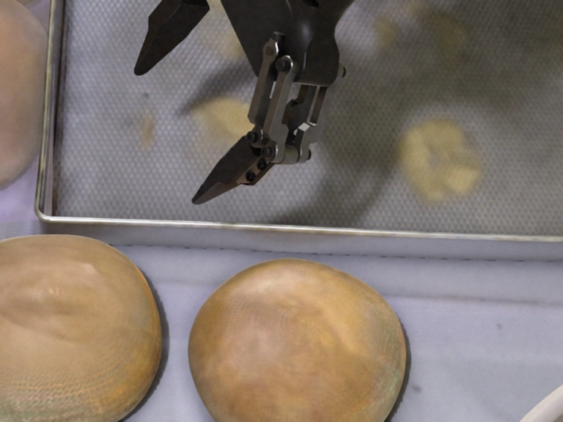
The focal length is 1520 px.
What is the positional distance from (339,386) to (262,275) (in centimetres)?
8.0

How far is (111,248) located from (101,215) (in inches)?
2.06

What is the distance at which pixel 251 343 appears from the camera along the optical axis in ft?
2.697

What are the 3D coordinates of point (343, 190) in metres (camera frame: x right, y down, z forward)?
(0.038, -0.012, 0.927)

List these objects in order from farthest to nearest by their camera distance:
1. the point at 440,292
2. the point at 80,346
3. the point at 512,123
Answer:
the point at 512,123 > the point at 440,292 > the point at 80,346

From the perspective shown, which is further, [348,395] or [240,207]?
[240,207]

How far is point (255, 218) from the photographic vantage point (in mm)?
913

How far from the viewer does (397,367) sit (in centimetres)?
84.5

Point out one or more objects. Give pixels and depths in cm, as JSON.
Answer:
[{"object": "golden bread roll", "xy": [286, 341], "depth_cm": 81.9}]

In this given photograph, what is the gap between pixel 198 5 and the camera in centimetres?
81.9

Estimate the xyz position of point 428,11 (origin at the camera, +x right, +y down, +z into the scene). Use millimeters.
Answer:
(96, -131, 997)

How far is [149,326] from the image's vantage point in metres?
0.839

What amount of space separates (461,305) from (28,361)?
0.257 m

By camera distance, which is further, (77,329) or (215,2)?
(215,2)

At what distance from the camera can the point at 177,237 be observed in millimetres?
889

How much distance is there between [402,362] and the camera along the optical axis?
2.794 ft

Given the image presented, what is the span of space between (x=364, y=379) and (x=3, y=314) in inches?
7.78

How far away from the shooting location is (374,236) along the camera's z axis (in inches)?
34.75
